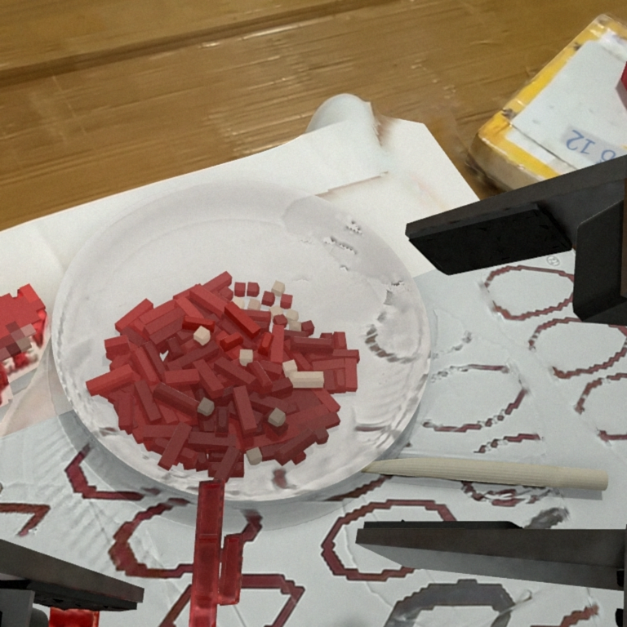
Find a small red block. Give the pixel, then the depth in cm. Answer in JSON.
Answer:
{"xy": [246, 322], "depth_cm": 42.1}

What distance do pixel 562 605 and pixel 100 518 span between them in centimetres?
20.2

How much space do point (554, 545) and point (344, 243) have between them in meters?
0.289

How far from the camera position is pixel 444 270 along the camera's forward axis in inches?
11.32

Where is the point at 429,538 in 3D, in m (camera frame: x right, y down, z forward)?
(0.029, 0.056, 0.220)

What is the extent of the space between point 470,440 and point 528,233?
0.185 metres

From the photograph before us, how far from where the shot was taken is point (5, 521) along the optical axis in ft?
1.216

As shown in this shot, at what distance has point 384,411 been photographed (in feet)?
1.380

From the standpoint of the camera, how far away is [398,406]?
416 millimetres

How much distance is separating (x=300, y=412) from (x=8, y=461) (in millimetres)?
130

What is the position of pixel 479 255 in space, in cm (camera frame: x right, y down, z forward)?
(5.1, -1.8, 27.4)

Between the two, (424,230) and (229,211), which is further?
(229,211)

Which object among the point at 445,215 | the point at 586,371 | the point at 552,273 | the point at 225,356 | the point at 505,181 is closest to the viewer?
the point at 445,215

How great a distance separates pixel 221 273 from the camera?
1.491ft

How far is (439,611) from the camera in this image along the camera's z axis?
0.376 metres

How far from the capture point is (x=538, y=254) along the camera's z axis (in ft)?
0.879

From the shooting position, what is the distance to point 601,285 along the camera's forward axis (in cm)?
17.7

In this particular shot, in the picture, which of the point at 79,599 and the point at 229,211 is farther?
the point at 229,211

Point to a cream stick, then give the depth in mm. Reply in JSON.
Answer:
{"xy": [446, 469], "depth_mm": 403}
